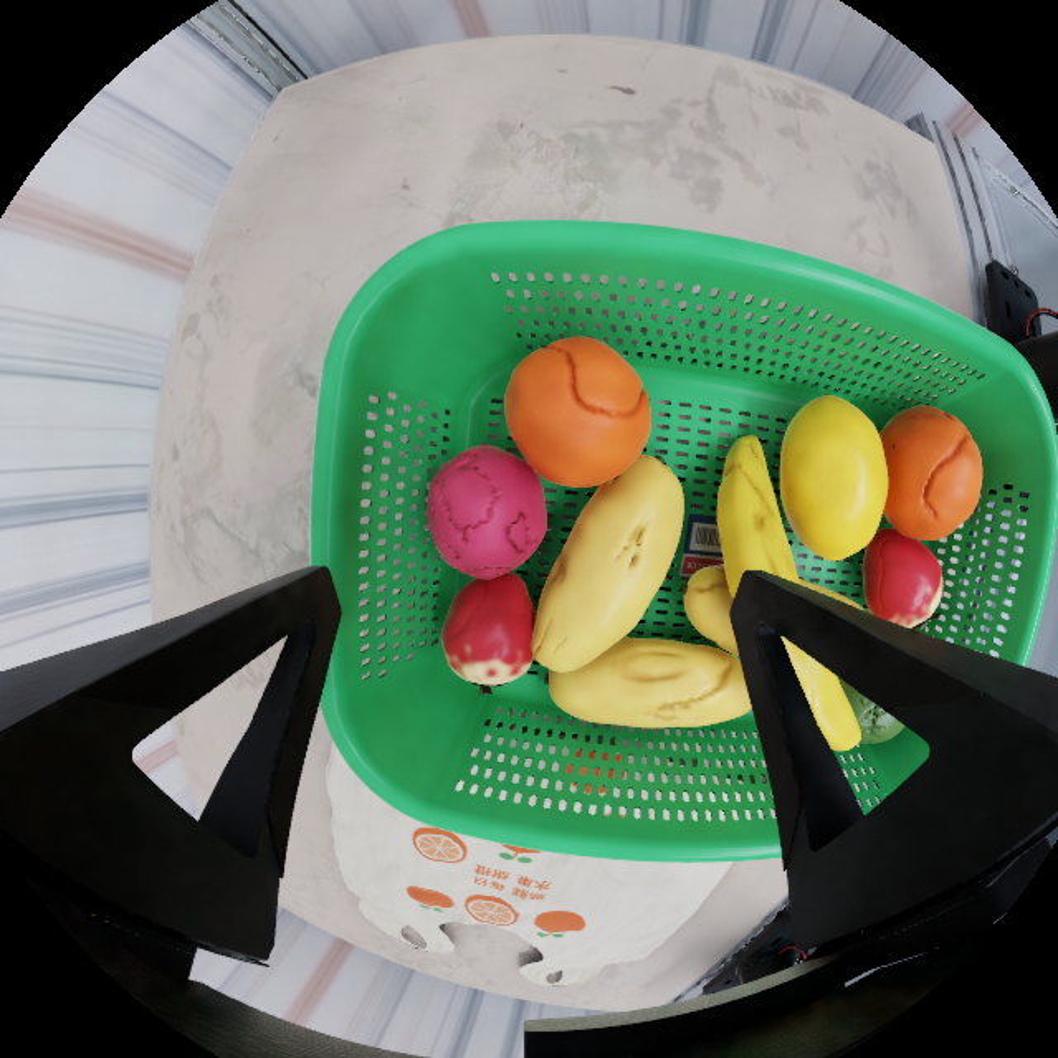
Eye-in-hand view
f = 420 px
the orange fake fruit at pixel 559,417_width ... 6.1 cm.
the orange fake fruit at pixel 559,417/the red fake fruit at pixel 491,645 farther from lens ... The red fake fruit.
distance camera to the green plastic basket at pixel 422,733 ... 20.3 cm.
